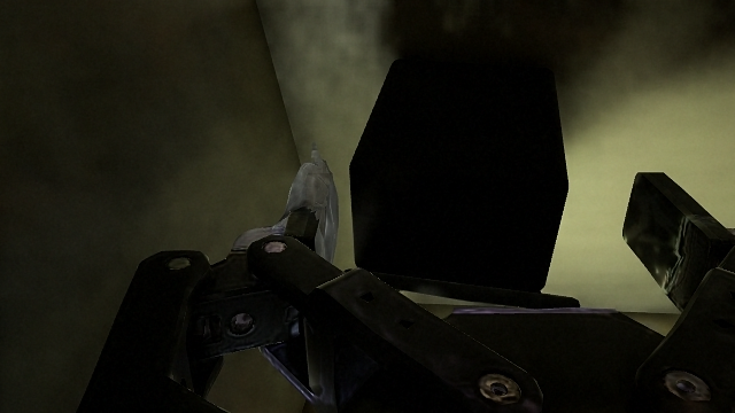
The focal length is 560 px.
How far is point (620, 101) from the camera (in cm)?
20.8
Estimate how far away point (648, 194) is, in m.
0.149
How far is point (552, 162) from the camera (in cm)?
15.4
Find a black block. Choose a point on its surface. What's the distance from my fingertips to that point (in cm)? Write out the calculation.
Where the fingertips would meet: pixel (472, 187), depth ≈ 17.4 cm
Black block: pixel (482, 235), depth ≈ 16.2 cm
Forward = object depth - fingertip depth = 16.2 - 17.4 = -1.2 cm
Right of the fingertips ≈ 0.1 cm
Down from the fingertips ≈ 1.5 cm
Straight-line distance = √(forward² + right² + down²) = √((-1.2)² + 0.1² + 1.5²) = 1.9 cm
